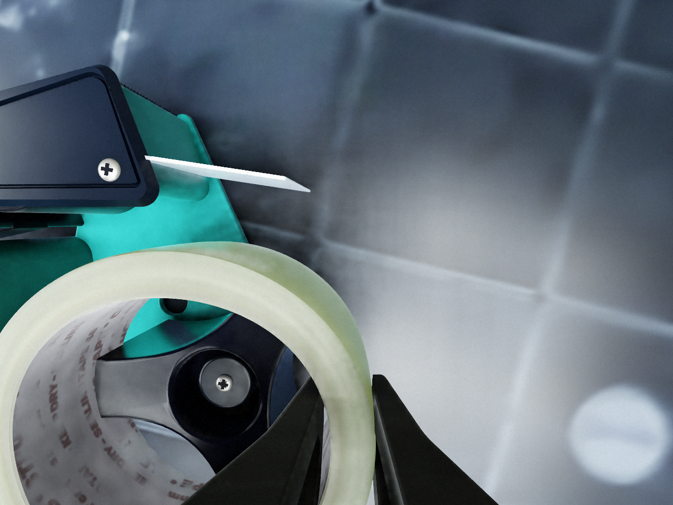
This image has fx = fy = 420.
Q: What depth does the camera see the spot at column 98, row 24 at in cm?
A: 18.2 centimetres
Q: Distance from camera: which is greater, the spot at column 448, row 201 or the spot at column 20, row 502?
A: the spot at column 448, row 201
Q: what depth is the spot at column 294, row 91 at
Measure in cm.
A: 18.0 centimetres
